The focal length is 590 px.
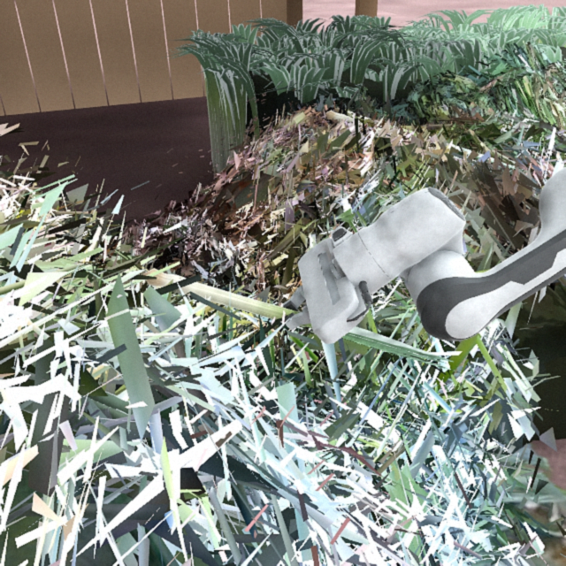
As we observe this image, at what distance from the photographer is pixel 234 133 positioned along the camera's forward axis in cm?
213.9

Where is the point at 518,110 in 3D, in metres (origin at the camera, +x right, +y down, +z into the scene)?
(0.696, -0.508, 1.752)

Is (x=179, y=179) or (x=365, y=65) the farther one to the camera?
(x=179, y=179)

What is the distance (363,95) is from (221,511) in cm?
143.8

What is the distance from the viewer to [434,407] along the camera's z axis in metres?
1.09

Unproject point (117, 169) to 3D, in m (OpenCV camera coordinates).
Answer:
(-0.749, -0.513, 2.677)

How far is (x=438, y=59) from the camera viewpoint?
6.637 ft

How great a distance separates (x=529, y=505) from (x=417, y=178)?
2.360 feet

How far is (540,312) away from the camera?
4.083 ft

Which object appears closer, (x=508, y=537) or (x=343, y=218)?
(x=508, y=537)

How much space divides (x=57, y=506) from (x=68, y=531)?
114 millimetres

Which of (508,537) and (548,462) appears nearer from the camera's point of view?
(508,537)

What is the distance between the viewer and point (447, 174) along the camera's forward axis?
52.14 inches

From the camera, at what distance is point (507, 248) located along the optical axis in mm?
1204

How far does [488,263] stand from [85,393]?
0.92m

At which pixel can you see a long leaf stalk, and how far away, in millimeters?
(361,339), 946 millimeters

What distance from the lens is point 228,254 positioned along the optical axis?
4.904ft

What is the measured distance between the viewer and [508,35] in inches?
83.60
